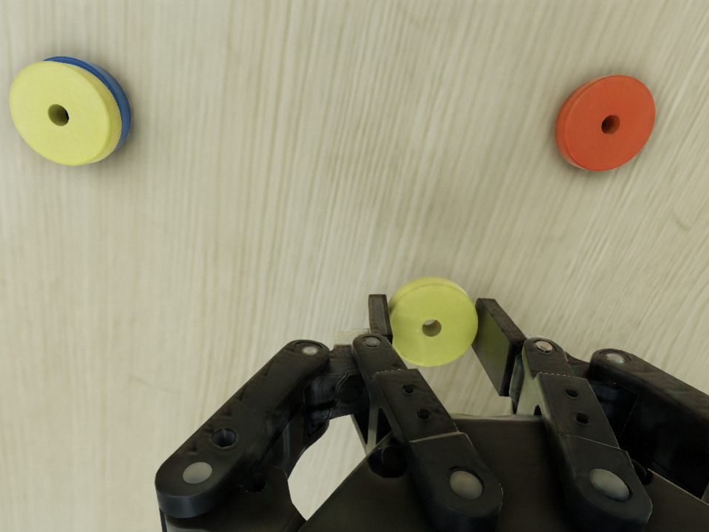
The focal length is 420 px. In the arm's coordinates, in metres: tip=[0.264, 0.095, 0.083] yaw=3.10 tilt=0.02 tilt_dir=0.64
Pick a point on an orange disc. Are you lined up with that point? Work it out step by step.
Orange disc: pixel (573, 117)
Where the gripper would land: (415, 283)
Gap right in the image: about 0.055 m
Gap up in the image: about 0.078 m
Image right, in the arm's axes = (cos(yaw), sin(yaw)) = (cos(3.10), sin(3.10)) = (-0.999, 0.042)
Image up, in the arm's axes = (-sin(yaw), cos(yaw)) = (-0.042, -0.999)
Move = gap right * image right + gap up * image up = 0.055 * (-0.999, 0.042) + 0.078 * (-0.042, -0.999) = (-0.058, -0.076) m
Goal = tip + move = (0.264, 0.095) + (-0.058, -0.076) = (0.206, 0.019) m
Length of the move = sqrt((-0.058)^2 + (-0.076)^2) = 0.096 m
Lined up (within 0.02 m)? 0.096 >= 0.02, so no
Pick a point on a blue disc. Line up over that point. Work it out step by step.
Blue disc: pixel (102, 75)
Where the gripper would land: (415, 283)
Gap right in the image: about -0.132 m
Gap up in the image: about 0.086 m
Image right, in the arm's axes = (cos(yaw), sin(yaw)) = (cos(3.10), sin(3.10)) = (-0.999, 0.042)
Image up, in the arm's axes = (-sin(yaw), cos(yaw)) = (-0.042, -0.999)
Move = gap right * image right + gap up * image up = -0.132 * (-0.999, 0.042) + 0.086 * (-0.042, -0.999) = (0.128, -0.091) m
Goal = tip + move = (0.264, 0.095) + (0.128, -0.091) = (0.392, 0.004) m
Length of the move = sqrt(0.128^2 + (-0.091)^2) = 0.157 m
Lined up already (within 0.02 m)? 0.157 >= 0.02, so no
